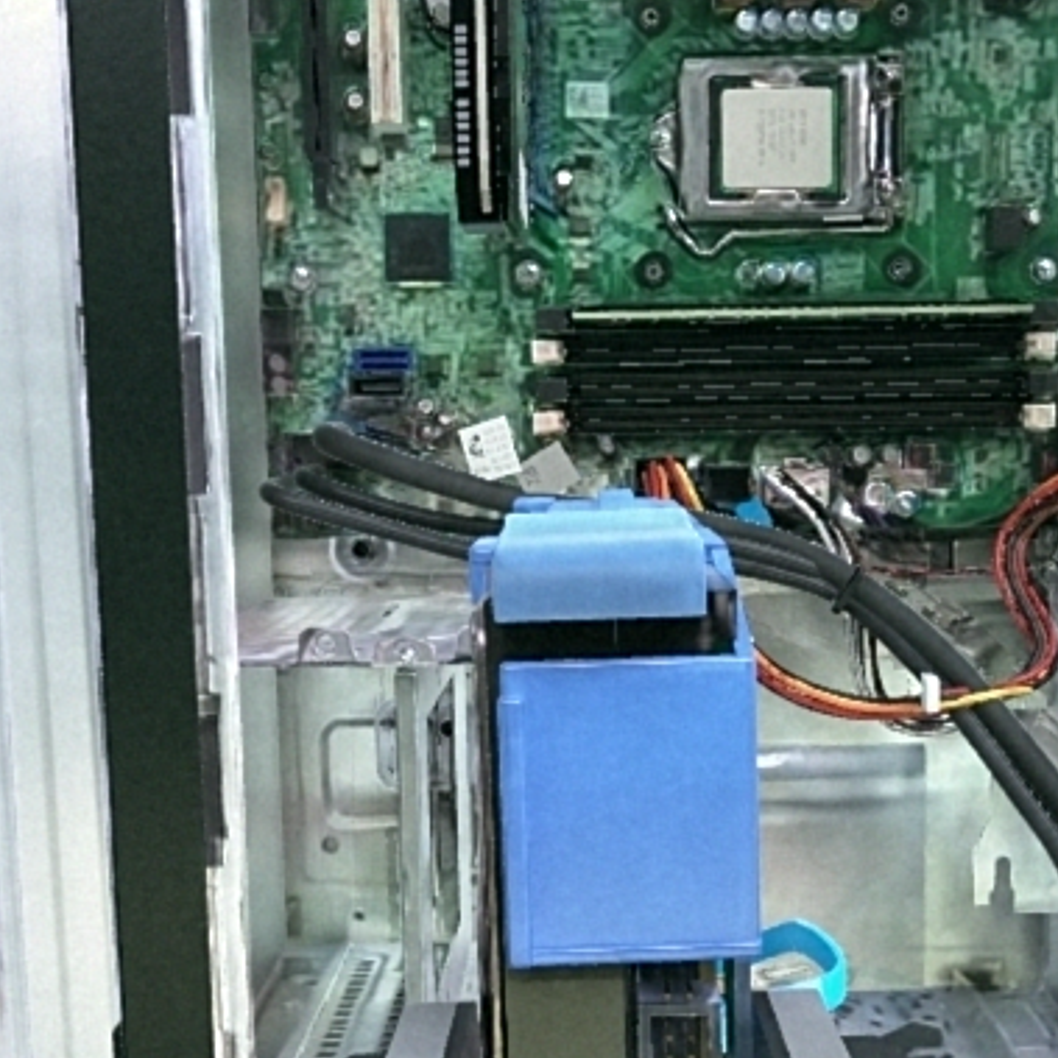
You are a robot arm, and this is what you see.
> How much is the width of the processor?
I'd put it at 37 millimetres.
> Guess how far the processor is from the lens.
It's about 465 millimetres away.
